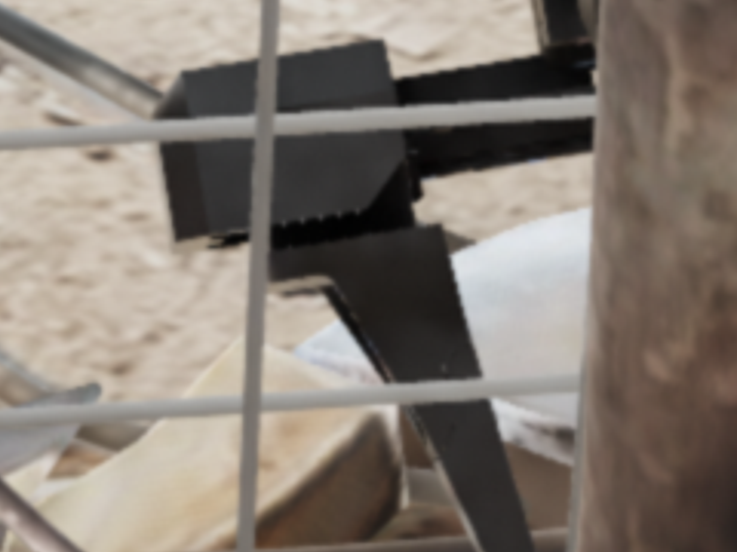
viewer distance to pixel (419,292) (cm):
121
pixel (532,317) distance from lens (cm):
151
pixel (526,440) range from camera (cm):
149
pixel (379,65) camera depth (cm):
121
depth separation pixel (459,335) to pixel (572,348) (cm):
28
